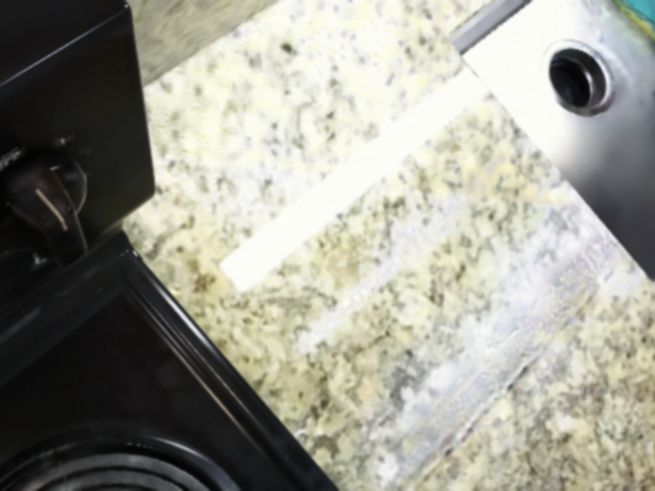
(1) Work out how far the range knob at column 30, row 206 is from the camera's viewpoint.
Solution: 29.6 centimetres
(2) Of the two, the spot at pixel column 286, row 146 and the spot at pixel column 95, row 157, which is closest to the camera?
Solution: the spot at pixel column 95, row 157
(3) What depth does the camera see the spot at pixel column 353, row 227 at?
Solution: 67.8 centimetres
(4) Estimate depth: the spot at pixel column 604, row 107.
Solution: 98.8 centimetres
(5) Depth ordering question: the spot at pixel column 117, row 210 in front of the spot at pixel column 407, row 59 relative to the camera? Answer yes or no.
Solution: yes
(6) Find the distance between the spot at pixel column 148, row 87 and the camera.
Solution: 64.8 centimetres
